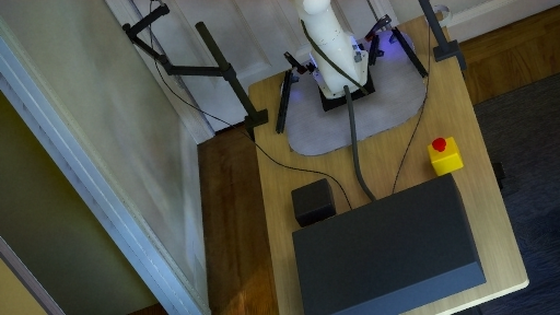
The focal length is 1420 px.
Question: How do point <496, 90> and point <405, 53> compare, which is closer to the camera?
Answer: point <405, 53>

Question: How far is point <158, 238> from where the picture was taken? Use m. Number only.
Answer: 4.89

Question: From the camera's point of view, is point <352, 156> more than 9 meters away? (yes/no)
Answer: no

